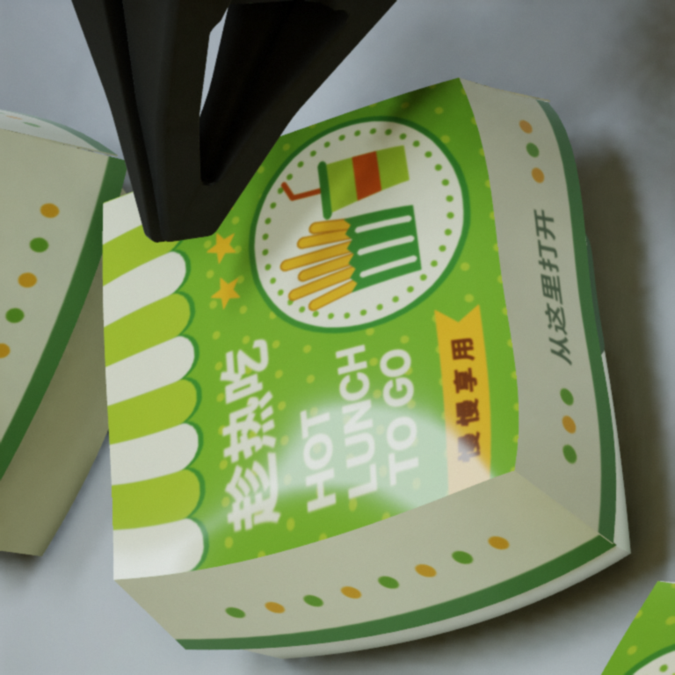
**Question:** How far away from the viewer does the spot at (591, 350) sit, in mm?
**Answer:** Approximately 525 millimeters

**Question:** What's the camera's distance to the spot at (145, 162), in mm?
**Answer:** Approximately 496 millimeters

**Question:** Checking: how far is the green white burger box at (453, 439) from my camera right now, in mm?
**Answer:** Approximately 504 millimeters

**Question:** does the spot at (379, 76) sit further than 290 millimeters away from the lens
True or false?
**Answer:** True

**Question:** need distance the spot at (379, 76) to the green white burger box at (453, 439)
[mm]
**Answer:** Approximately 163 millimeters

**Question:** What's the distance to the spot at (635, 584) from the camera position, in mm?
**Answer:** Approximately 552 millimeters

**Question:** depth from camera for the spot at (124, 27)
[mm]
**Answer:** Approximately 478 millimeters

